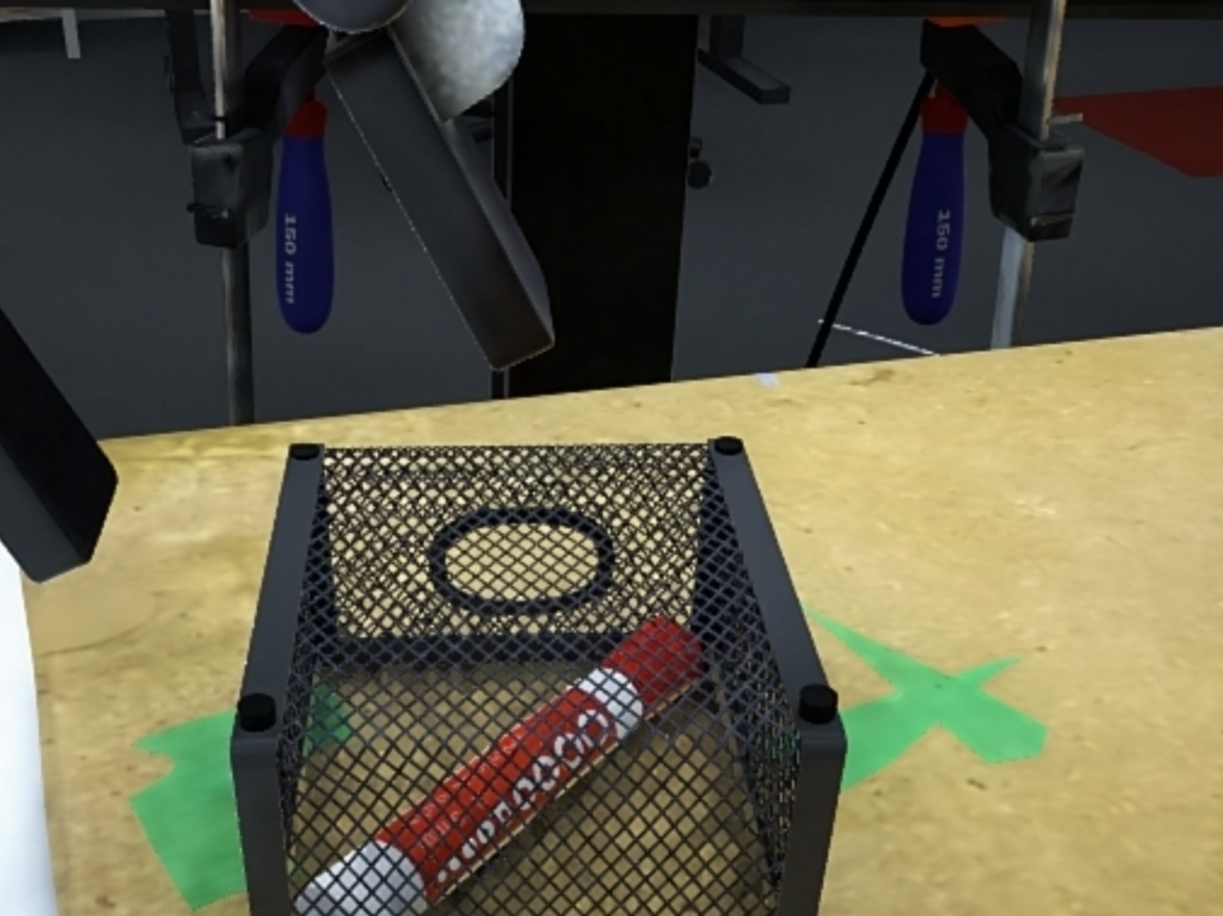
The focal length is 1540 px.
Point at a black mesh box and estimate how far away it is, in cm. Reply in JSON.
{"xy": [299, 592], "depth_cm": 28.7}
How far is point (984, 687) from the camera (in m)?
0.365
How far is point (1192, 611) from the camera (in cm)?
39.2
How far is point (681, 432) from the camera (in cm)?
47.9
